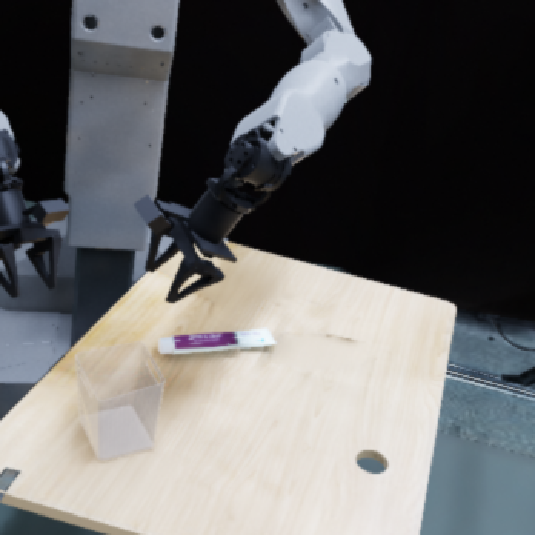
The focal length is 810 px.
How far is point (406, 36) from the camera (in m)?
2.632
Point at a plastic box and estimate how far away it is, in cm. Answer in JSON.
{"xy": [116, 394], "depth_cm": 118.2}
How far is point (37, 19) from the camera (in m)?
2.707
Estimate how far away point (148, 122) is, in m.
1.650
